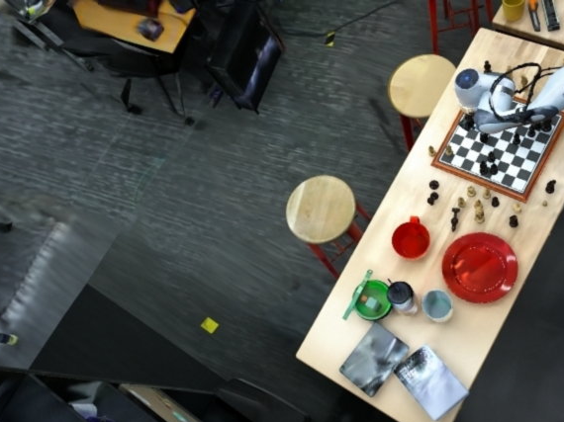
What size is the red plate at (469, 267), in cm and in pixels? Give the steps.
Actual size ~ 25.9 cm
Edge pixels: (441, 267), (518, 267)
Apparent size = 518 - 441 = 77 px
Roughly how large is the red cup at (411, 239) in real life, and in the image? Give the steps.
Actual size ~ 13.9 cm
Edge pixels: (396, 252), (426, 228)
Apparent size = sqrt((426 - 396)**2 + (252 - 228)**2) = 38 px
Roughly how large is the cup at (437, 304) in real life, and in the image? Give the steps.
Actual size ~ 11.1 cm
Edge pixels: (437, 289), (437, 321)
Apparent size = 321 - 289 = 32 px
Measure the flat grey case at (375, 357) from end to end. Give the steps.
Actual size ~ 22.0 cm
Edge pixels: (355, 384), (393, 334)
Apparent size = sqrt((393 - 355)**2 + (384 - 334)**2) = 63 px
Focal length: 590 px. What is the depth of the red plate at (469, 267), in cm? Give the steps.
Distance from the camera = focal length * actual size / apparent size = 590 * 25.9 / 77 = 198.5 cm
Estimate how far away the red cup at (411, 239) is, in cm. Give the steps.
Distance from the camera = focal length * actual size / apparent size = 590 * 13.9 / 38 = 215.8 cm
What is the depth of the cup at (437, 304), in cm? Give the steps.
Distance from the camera = focal length * actual size / apparent size = 590 * 11.1 / 32 = 204.7 cm
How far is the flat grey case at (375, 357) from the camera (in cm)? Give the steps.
Distance from the camera = focal length * actual size / apparent size = 590 * 22.0 / 63 = 206.0 cm
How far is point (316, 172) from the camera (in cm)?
355.1
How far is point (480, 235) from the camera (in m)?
2.111
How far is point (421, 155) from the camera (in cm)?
230.6
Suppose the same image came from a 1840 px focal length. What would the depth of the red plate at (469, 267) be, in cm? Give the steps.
Distance from the camera = focal length * actual size / apparent size = 1840 * 25.9 / 77 = 618.9 cm
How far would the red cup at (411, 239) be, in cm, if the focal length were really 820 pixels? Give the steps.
Distance from the camera = focal length * actual size / apparent size = 820 * 13.9 / 38 = 299.9 cm
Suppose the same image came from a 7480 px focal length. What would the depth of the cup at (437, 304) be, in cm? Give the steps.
Distance from the camera = focal length * actual size / apparent size = 7480 * 11.1 / 32 = 2594.6 cm
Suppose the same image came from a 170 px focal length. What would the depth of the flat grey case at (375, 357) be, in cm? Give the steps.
Distance from the camera = focal length * actual size / apparent size = 170 * 22.0 / 63 = 59.4 cm
